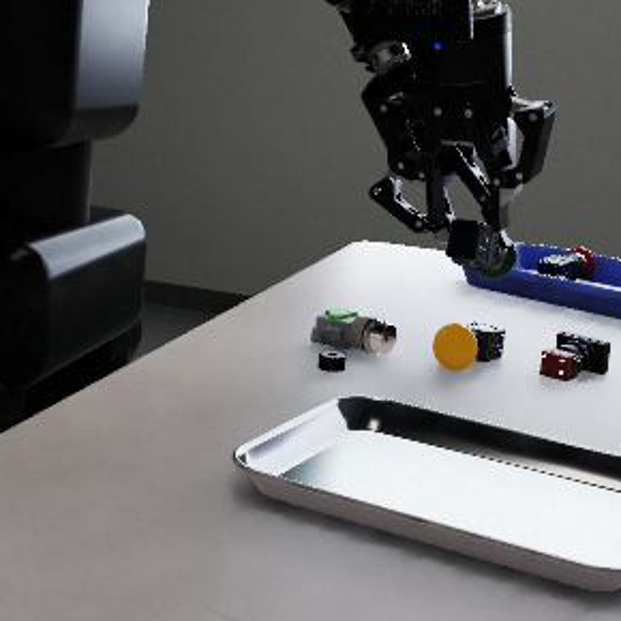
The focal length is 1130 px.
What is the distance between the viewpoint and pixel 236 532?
586 mm

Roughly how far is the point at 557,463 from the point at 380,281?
23.74 inches

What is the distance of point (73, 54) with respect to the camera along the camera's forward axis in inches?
35.82

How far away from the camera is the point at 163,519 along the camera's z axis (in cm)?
59.3

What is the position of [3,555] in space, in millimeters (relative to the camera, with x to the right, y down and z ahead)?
(-144, 114, 534)

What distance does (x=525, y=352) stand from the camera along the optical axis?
103.1cm

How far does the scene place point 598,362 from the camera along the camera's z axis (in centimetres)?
96.7

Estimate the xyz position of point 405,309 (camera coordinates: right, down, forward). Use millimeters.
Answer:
(98, -1, 1163)

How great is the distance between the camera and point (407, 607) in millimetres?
524

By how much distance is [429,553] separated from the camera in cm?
58.4

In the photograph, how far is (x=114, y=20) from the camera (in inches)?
38.27

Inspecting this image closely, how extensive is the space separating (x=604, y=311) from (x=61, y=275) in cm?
59.0

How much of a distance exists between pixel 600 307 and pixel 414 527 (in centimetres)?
68.7

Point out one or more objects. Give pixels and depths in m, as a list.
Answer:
- metal tray (367, 476): 0.680 m
- black switch (564, 362): 0.937 m
- push button switch (467, 249): 0.900 m
